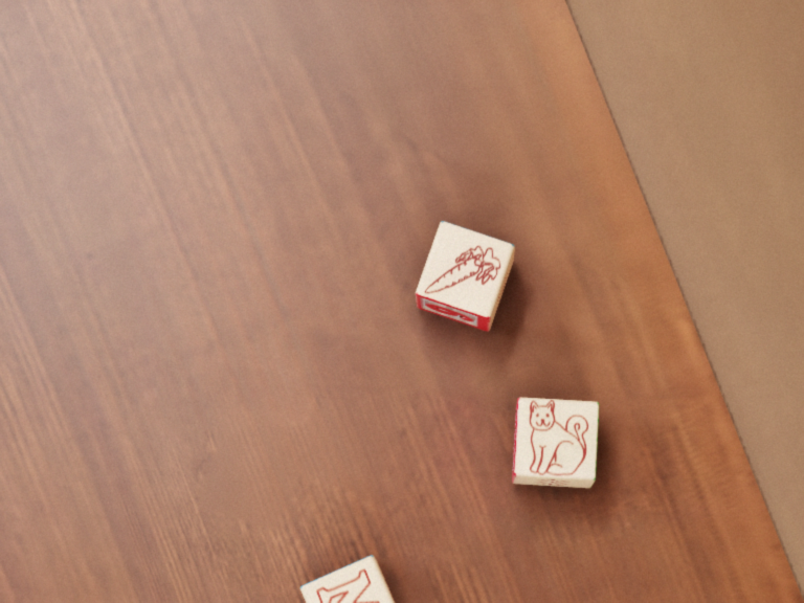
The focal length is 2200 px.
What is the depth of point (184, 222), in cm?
86.2
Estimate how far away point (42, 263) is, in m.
0.86
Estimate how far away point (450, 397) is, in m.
0.85
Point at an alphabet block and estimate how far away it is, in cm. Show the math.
Pixel: (541, 434)
Edges: (514, 440), (597, 445)
Span in the image = √((597 - 514)² + (445 - 440)²) = 83 px
Actual span ≈ 3.1 cm
Distance from the camera = focal length · actual span / span in the image = 2200 · 3.1 / 83 = 82.2 cm
